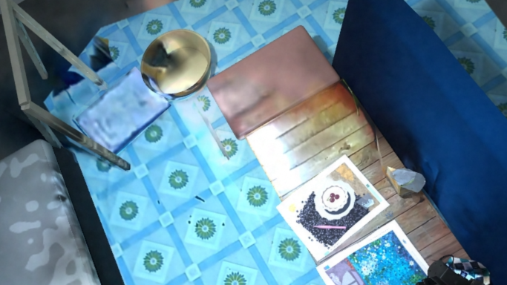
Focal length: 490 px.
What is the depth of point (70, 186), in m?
2.222
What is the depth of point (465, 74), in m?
1.442
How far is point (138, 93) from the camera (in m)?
2.525
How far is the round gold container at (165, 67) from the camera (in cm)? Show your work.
Physical size ≈ 36.4 cm
Edge pixels: (175, 29), (175, 100)
Size in pixels = 100 − 29 = 71 px
Distance from the camera = focal length × physical size / size in pixels = 490 × 36.4 / 71 = 251.2 cm
